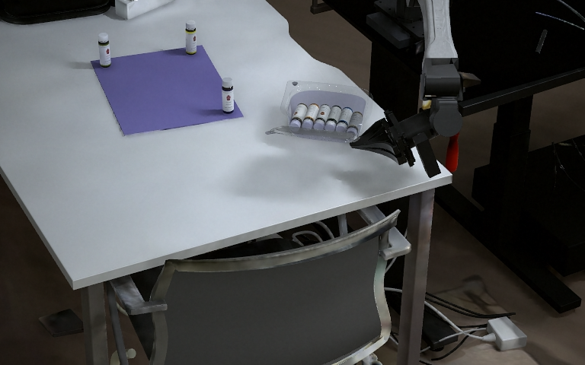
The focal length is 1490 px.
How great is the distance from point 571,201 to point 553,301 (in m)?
0.326

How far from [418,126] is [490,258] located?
1186 millimetres

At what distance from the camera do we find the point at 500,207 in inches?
153.76

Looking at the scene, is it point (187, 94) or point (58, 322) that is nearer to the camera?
point (187, 94)

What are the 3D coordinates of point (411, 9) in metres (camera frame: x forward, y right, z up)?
(3.368, 0.269, 0.391)

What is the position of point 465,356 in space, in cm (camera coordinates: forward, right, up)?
(367.1, 42.5, -42.8)

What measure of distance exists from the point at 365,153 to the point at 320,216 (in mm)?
229

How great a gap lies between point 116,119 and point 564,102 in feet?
6.532

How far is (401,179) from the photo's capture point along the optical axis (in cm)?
297.5

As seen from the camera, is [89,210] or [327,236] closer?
[89,210]

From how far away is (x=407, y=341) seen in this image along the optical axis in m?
3.230

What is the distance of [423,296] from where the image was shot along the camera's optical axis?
3.165 metres

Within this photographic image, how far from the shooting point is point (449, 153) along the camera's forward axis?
333.8cm

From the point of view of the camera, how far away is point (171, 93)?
3.232 metres

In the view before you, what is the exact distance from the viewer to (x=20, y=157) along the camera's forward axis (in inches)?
118.67

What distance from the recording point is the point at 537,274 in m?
3.886

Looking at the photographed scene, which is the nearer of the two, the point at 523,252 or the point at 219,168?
the point at 219,168

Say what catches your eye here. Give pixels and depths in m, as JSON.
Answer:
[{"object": "clear container", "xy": [298, 94], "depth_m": 3.154}, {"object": "white bottle", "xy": [228, 101], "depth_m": 3.144}, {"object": "purple mat", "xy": [158, 79], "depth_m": 3.280}]
